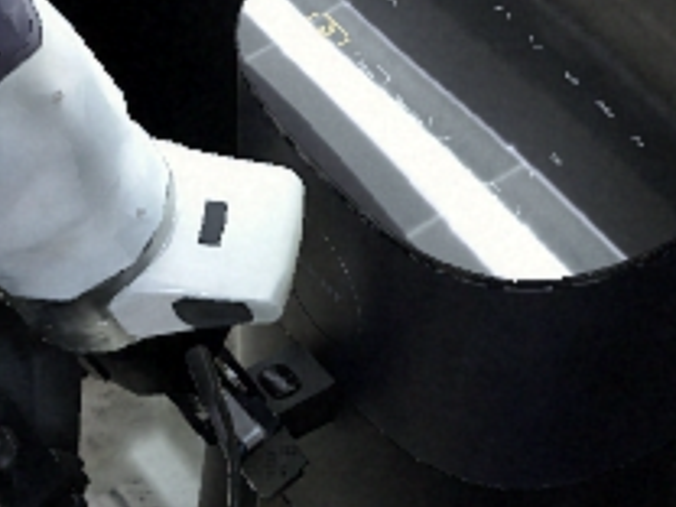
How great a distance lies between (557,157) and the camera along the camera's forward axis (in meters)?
1.08

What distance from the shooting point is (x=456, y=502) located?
114.7 centimetres

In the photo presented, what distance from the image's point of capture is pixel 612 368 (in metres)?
1.08

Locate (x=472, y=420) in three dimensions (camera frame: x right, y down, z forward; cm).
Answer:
(6.0, 7.4, 110.3)

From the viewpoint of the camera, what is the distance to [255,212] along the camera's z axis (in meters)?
1.00

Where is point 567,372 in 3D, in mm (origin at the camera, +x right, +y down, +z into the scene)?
(98, 51, 1076)

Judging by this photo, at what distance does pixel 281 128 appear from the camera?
3.612 feet

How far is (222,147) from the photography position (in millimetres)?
1344

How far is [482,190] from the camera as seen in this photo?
1068 mm

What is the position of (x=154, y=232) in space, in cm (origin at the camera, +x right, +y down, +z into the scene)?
(-7.3, -0.8, 99.0)

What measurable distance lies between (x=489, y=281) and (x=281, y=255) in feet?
0.31

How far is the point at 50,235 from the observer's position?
949 mm

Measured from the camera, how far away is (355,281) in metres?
1.10
